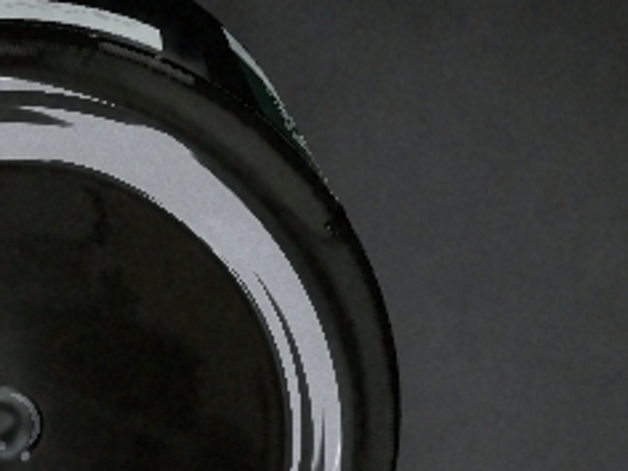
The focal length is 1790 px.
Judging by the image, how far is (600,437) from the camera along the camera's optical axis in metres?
0.27

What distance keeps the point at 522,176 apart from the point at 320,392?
124 mm

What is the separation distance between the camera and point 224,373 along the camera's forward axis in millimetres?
141

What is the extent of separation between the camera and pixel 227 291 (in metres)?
0.14

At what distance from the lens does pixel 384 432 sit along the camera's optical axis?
14.3 cm

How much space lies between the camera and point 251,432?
14.2cm

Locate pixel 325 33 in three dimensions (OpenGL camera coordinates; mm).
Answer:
(2, 28, -252)

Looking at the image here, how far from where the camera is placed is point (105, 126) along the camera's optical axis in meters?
0.13

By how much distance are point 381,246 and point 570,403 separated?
0.120ft

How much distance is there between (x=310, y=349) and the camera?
0.459ft

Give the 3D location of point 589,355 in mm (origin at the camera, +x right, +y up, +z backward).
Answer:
(40, -17, -267)

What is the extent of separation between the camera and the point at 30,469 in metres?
0.14
